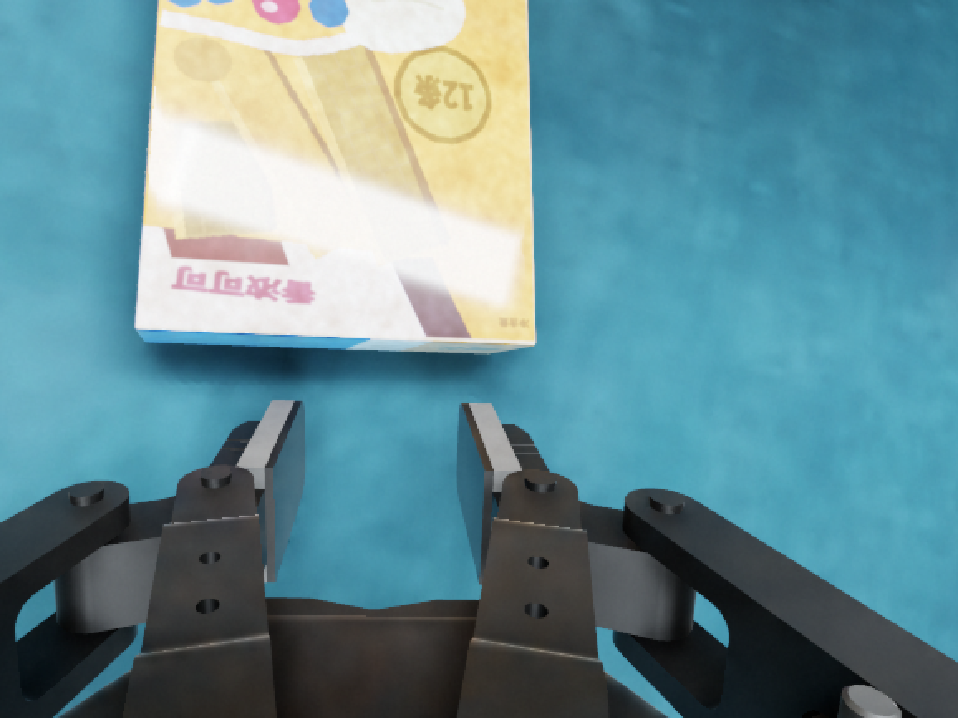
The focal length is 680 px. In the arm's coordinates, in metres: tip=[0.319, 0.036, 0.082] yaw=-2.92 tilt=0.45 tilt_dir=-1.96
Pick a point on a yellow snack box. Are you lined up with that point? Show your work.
Yellow snack box: at (284, 5)
Spot straight below the gripper: (359, 447)
Error right in the picture ≈ -0.027 m
Error up in the picture ≈ 0.099 m
Picture right, in the arm's axes = (cos(yaw), sin(yaw)) = (cos(-2.92), sin(-2.92)) = (-0.976, -0.220)
Picture up, in the arm's axes = (-sin(yaw), cos(yaw)) = (0.220, -0.976)
Move = error right × picture right + error up × picture up = -0.027 × (-0.976, -0.220) + 0.099 × (0.220, -0.976) = (0.048, -0.091) m
Goal = tip + move = (0.319, 0.036) + (0.048, -0.091) = (0.367, -0.055) m
Distance to move = √(0.048² + (-0.091)²) = 0.103 m
Lined up (within 0.02 m)? 0.103 ≥ 0.02, so no
